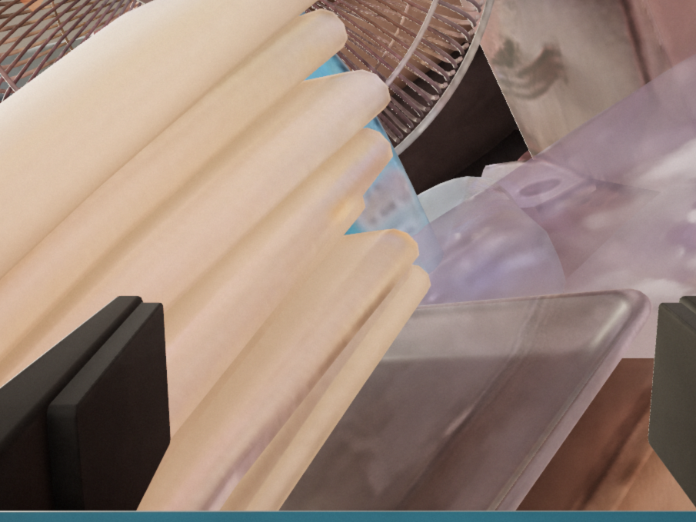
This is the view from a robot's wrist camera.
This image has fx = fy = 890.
distance from camera to pixel [679, 389]? Answer: 120 mm.
More than 200 mm between the camera and pixel [274, 380]? Answer: Yes.
What's the depth to pixel [317, 47]? Answer: 305 mm.
whats closer to the camera pixel [97, 275] or pixel [364, 339] Answer: Pixel [97, 275].
Now find how far pixel [317, 47] is from pixel [274, 380]. Answer: 114 mm.
